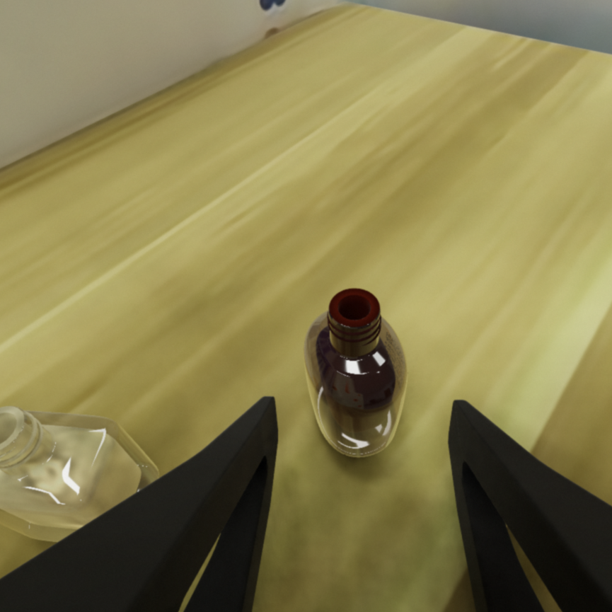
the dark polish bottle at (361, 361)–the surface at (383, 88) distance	238 mm.
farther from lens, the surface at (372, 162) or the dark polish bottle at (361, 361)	The surface at (372, 162).
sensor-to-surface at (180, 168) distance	245 mm.
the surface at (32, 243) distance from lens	213 mm.
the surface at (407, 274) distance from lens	182 mm.
